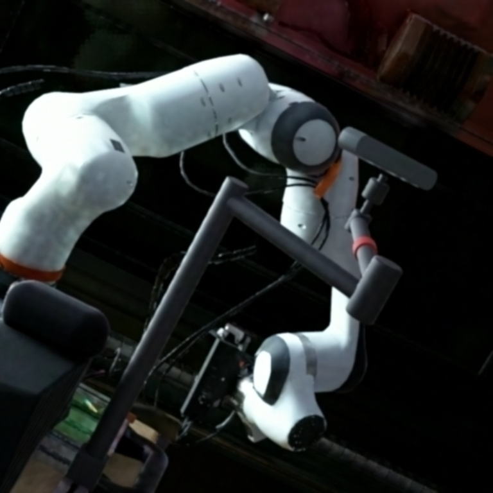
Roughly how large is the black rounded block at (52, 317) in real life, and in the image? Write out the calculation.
True size ≈ 14.3 cm
Edge pixels: (6, 295), (106, 344)
Size in pixels = √((106 − 6)² + (344 − 295)²) = 111 px
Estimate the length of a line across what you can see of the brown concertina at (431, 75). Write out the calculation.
True size ≈ 14.6 cm
Edge pixels: (418, 101), (452, 35)
Size in pixels = √((452 − 418)² + (101 − 35)²) = 74 px
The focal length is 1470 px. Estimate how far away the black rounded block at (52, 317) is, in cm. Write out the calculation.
Depth = focal length × true size / size in pixels = 1470 × 14.3 / 111 = 189.4 cm
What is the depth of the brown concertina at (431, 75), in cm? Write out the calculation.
Depth = focal length × true size / size in pixels = 1470 × 14.6 / 74 = 290.0 cm
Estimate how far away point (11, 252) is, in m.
2.10
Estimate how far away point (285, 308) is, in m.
2.89
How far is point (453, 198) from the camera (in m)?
2.82
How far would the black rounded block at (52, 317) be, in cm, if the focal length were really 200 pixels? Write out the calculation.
Depth = focal length × true size / size in pixels = 200 × 14.3 / 111 = 25.8 cm
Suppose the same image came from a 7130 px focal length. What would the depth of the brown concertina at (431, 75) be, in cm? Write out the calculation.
Depth = focal length × true size / size in pixels = 7130 × 14.6 / 74 = 1406.7 cm
